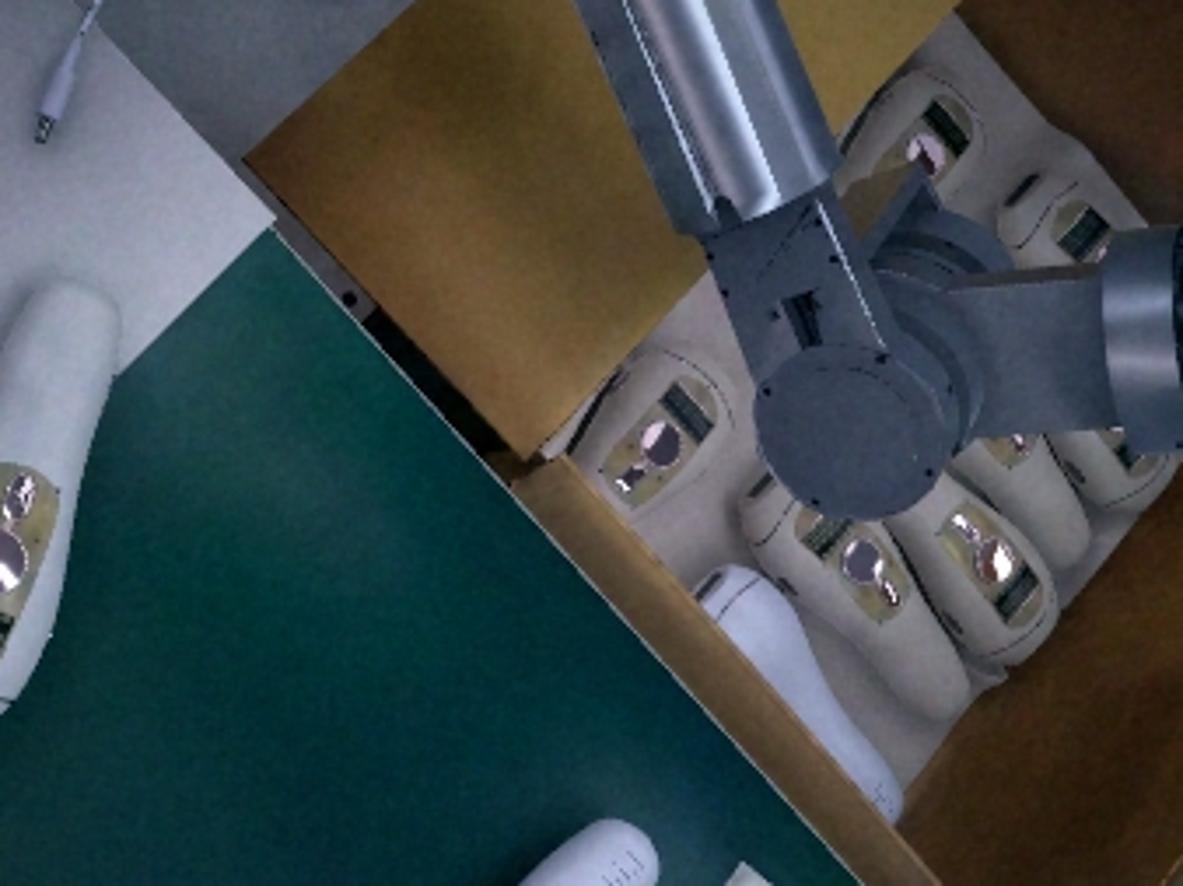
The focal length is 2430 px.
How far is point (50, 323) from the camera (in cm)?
100.1
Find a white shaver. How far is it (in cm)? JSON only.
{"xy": [915, 649], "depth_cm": 144.4}
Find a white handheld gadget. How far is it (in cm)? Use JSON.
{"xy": [981, 607], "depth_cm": 146.0}
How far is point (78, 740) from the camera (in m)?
1.02
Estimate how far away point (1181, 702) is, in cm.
133.8
